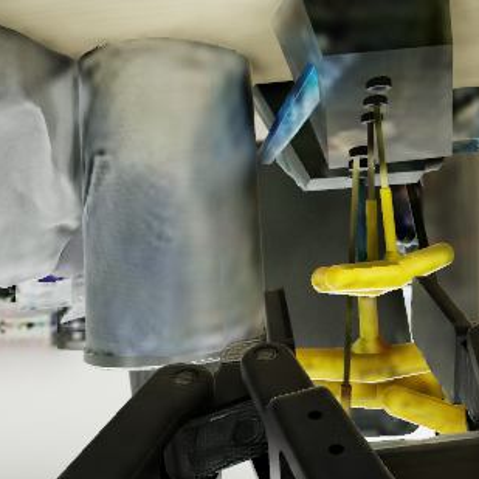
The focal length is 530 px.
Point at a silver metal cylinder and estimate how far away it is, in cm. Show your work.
Pixel: (188, 168)
Opposite edges: (82, 205), (258, 201)
Apparent size = √((258 - 82)² + (205 - 201)²) = 176 px
Real size ≈ 8.7 cm
Depth = focal length · real size / apparent size = 530 · 8.7 / 176 = 26.2 cm
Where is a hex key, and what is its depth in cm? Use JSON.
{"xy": [372, 275], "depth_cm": 23.2}
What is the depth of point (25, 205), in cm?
27.3
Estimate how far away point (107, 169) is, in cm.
25.3
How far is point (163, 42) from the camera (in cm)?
25.5
